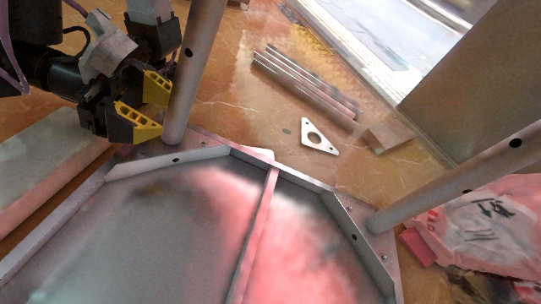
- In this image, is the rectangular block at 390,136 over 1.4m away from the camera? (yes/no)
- no
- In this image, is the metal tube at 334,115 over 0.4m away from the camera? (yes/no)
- yes
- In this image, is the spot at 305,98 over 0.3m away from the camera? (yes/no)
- yes
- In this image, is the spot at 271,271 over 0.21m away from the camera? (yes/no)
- yes
